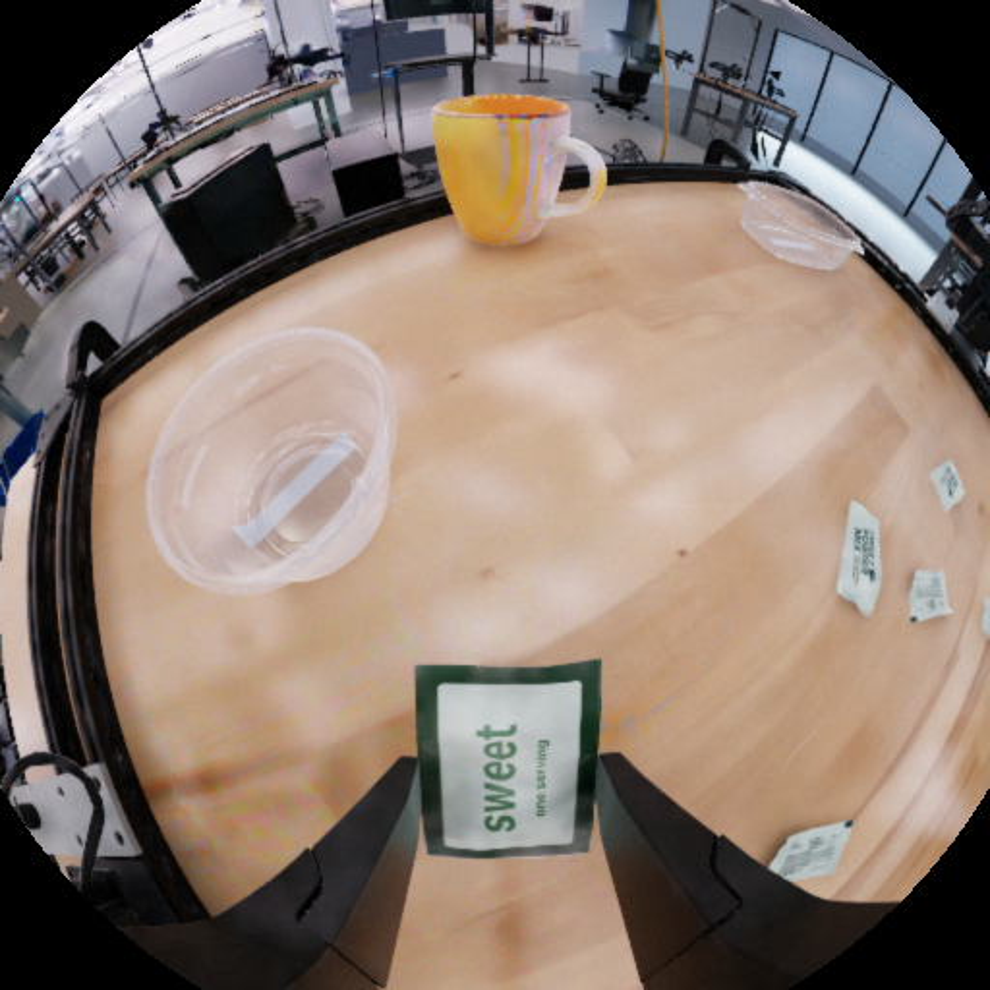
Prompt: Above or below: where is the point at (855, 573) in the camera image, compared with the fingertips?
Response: Above.

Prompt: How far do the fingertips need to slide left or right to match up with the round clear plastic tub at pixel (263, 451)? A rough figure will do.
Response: 12cm left.

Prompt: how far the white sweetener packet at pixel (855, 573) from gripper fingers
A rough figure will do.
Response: 20cm.

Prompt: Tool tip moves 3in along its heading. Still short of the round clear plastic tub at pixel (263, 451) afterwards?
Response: Yes.

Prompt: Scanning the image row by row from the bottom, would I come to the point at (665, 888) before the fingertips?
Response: Yes.

